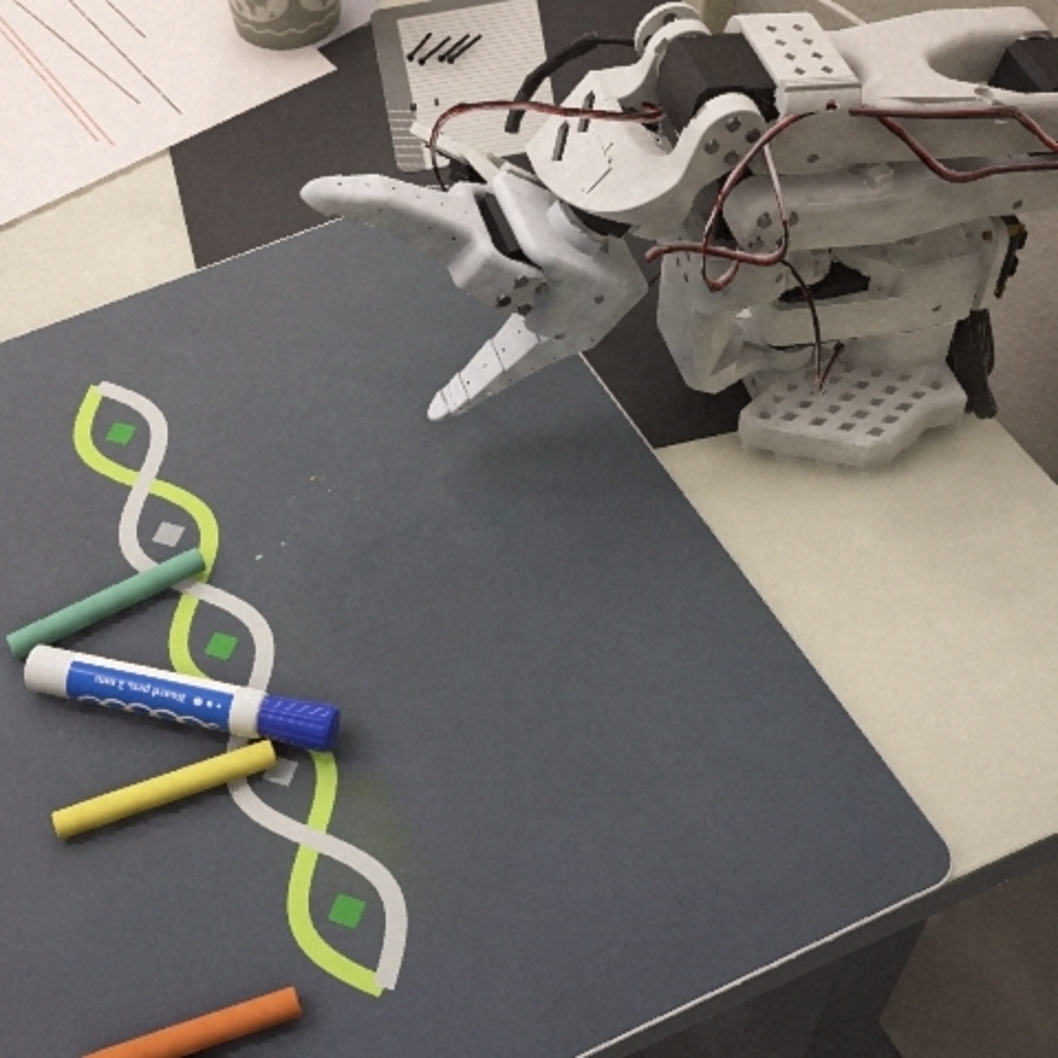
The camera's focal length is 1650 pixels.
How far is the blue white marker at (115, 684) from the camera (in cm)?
62.4
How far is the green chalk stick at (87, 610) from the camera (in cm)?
62.6
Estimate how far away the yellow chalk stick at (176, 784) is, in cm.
57.1
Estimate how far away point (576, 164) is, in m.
0.574
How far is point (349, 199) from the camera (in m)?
0.546
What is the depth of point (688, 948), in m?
0.537
